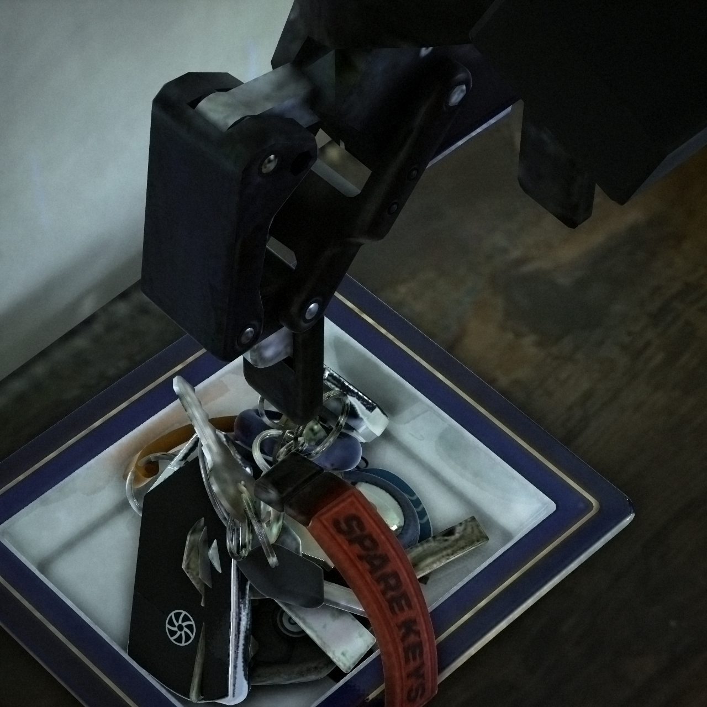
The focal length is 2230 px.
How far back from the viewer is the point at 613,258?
765mm

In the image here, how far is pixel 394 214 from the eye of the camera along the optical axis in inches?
18.68

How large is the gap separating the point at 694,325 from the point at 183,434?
18.5 centimetres

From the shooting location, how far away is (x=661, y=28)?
1.179 feet

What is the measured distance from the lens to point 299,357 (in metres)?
0.498

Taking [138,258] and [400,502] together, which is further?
[138,258]

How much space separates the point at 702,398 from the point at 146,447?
186 millimetres

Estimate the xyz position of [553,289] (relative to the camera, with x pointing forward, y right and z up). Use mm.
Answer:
(755, 68, 22)

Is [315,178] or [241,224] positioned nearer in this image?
[241,224]

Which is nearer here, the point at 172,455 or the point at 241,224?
the point at 241,224

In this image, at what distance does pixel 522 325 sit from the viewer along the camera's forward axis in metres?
0.744

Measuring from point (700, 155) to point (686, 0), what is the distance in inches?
17.39

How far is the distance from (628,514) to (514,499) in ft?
0.117

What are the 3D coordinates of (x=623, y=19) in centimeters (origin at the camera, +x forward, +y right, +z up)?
(35.8, 4.3, 5.4)

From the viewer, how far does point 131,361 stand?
0.727m

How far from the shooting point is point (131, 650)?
2.114 feet

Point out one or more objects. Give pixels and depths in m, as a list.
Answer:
- keys [135,475]: 0.666 m

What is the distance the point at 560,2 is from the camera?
35.6cm
